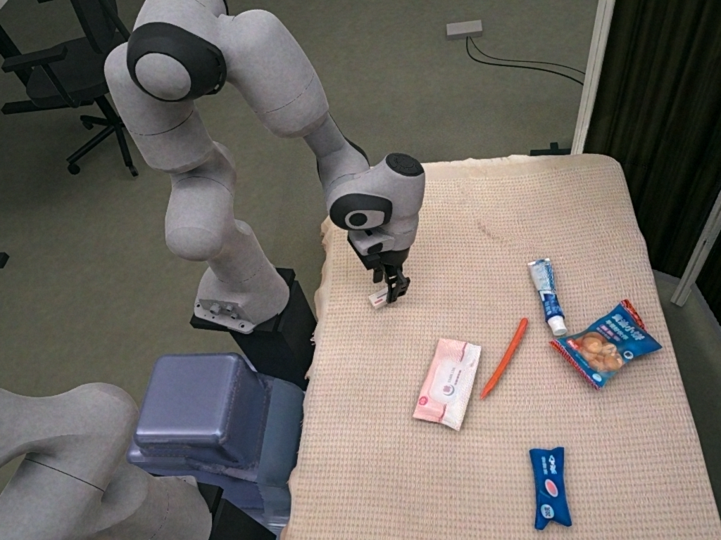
how far between the pink wet wipes pack located at (458, 365) and the blue wrapped packet located at (553, 469)
Tell me briefly.
Close to 0.249 m.

distance from camera to the pink wet wipes pack located at (458, 365)? Tell me briefly.
The depth is 1.088 m.

In this picture, how far from the camera is the spot at pixel (197, 537)? Tell me briefly.
The depth is 0.955 m.

does the spot at pixel (687, 114) sit closer to the lens than the blue snack bag located at (618, 326) does
no

Measure how much further back the spot at pixel (214, 370) is relative to the blue wrapped packet located at (553, 469). Tell me briefly.
By about 0.217 m.

From this vantage point, how far off is the spot at pixel (687, 157)? Tell me briefly.
The depth is 1.455 m.

Depth to the spot at pixel (132, 82), please. Tell me briefly.
That's 0.763 m.

How far does the spot at pixel (214, 370) sit from the blue snack bag located at (618, 326)? Tell me briefly.
Roughly 0.815 m in a straight line.

